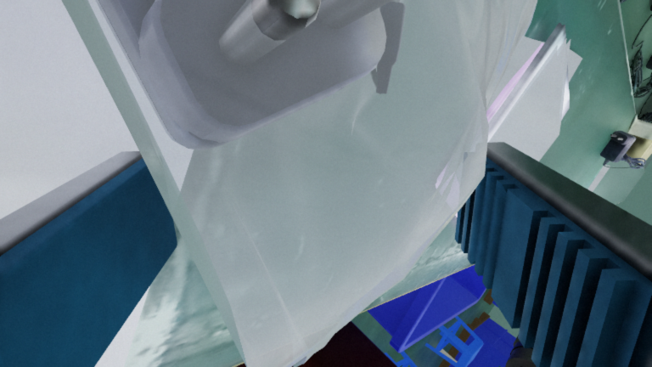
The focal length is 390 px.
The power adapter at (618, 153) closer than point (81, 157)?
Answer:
no
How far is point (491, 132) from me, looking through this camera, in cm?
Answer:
The camera is 28.2 cm from point (491, 132).
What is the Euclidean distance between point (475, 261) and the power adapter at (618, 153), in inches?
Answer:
approx 37.4 in
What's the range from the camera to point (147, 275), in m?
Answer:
It's 0.073 m away.
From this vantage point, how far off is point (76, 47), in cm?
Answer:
It's about 9.4 cm away.
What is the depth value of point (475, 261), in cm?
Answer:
7.4 cm or so.
